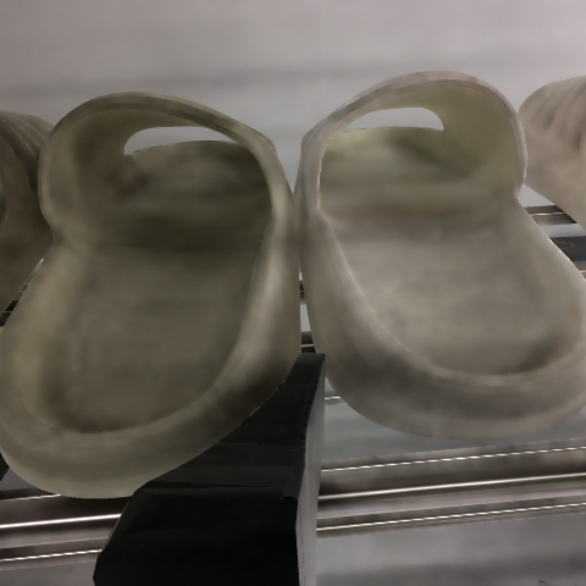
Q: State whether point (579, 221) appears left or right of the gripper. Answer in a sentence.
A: The answer is right.
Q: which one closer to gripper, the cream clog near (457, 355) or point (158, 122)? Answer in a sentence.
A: Go with the cream clog near (457, 355).
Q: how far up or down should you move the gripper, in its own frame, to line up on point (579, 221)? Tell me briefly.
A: A correction of 17mm up.
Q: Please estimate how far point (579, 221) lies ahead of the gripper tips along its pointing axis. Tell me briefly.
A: About 116mm, forward only.
